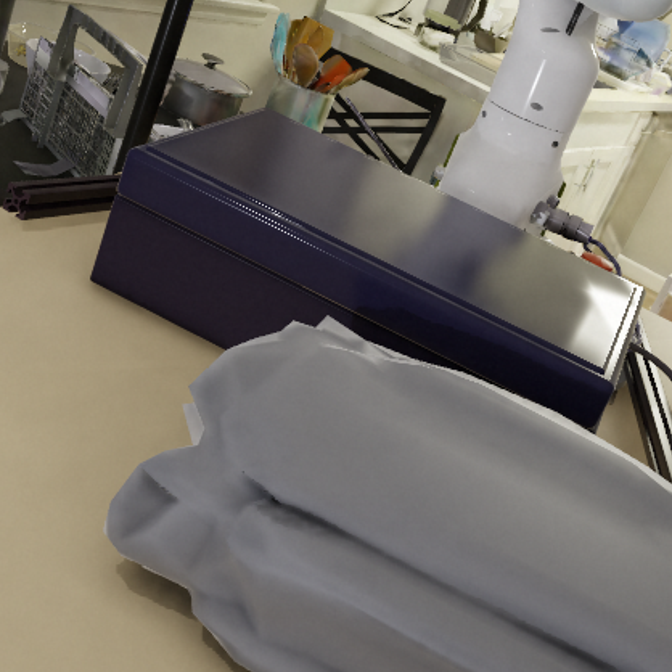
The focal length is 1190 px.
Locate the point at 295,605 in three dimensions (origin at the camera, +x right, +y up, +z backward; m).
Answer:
(-0.020, -0.132, -0.581)

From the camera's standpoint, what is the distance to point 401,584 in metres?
0.58

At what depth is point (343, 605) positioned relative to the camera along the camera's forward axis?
22.34 inches

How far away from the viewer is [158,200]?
94.5 centimetres

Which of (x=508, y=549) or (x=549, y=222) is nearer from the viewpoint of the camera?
(x=508, y=549)

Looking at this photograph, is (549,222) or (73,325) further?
(549,222)

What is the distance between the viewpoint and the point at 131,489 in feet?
2.07

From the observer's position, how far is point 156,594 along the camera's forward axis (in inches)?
25.89

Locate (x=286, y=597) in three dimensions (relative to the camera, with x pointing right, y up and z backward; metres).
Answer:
(-0.024, -0.128, -0.580)

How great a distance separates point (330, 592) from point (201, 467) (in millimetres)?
107

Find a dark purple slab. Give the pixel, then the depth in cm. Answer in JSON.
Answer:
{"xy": [240, 176], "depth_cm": 96.8}

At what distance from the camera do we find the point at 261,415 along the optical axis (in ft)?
2.20

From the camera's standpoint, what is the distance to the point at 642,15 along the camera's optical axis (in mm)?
1277

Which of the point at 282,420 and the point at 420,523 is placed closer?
the point at 420,523

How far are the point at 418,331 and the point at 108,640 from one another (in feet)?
1.26

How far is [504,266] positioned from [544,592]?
0.46 metres

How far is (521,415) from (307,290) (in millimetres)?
218

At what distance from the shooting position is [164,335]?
3.141ft

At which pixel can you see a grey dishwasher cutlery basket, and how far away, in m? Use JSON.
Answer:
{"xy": [71, 103], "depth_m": 1.972}

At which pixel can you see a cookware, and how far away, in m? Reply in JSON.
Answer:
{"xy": [204, 79], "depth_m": 2.500}
